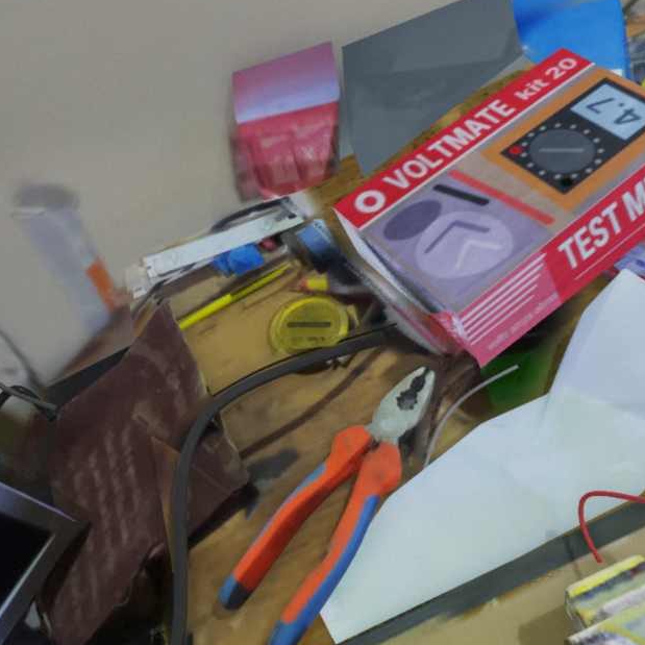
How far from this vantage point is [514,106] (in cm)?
39.0

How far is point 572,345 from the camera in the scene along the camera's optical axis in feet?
1.263

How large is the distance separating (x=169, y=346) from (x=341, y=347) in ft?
0.482

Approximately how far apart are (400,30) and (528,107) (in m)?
0.150

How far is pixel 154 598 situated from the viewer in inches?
18.08

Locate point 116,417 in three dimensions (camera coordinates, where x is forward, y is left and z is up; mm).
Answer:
(493, 172, -77)

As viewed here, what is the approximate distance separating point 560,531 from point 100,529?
13.53 inches

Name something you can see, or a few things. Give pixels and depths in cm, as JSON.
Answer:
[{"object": "grey panel", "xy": [382, 67], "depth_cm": 48.0}, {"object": "red multimeter box", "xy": [505, 251], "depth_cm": 36.6}, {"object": "red packet", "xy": [279, 114], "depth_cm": 49.8}]

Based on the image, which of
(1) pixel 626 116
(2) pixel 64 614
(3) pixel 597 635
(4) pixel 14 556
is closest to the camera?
(3) pixel 597 635

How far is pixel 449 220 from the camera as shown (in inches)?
15.00

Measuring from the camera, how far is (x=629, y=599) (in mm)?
275

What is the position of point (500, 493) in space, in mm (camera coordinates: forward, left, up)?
(367, -108, -103)

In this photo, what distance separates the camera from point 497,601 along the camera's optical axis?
1.089 feet

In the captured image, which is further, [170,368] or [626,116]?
[170,368]

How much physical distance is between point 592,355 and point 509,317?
0.059 m

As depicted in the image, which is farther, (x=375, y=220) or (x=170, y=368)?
(x=170, y=368)

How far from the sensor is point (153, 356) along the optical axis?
0.496 meters

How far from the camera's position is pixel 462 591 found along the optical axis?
13.36 inches
